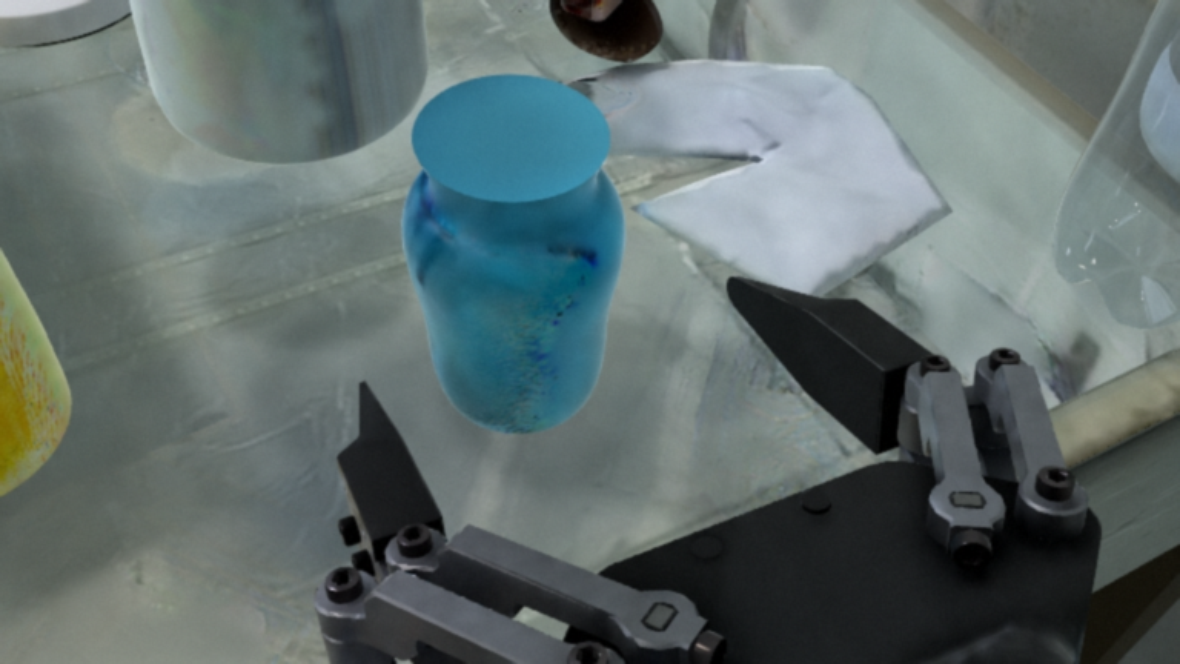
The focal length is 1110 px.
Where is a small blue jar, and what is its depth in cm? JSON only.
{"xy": [484, 289], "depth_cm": 25.2}
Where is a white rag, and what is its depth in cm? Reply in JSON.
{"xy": [805, 217], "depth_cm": 35.8}
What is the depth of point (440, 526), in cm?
18.6
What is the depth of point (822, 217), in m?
0.359
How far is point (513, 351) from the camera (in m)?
0.268
